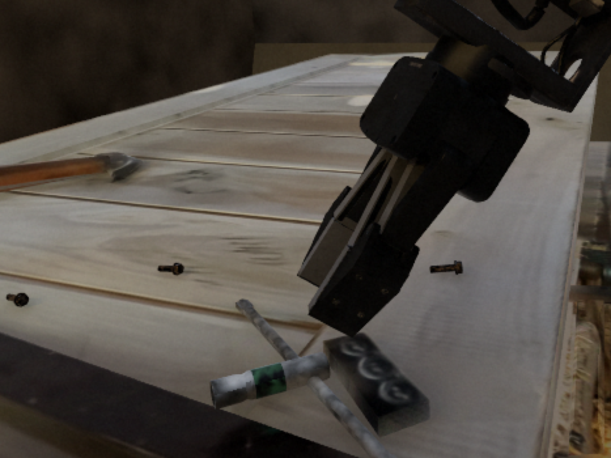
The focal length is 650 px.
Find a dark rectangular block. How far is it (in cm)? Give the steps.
Location: (374, 368)
Edge pixels: (352, 396), (397, 365)
Apparent size = √((397 − 352)² + (396 − 365)²) = 55 px
Real size ≈ 3.0 cm
Distance = focal length × real size / apparent size = 650 × 3.0 / 55 = 35.5 cm
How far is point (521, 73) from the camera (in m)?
0.312
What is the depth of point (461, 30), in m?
0.303
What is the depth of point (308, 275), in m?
0.358
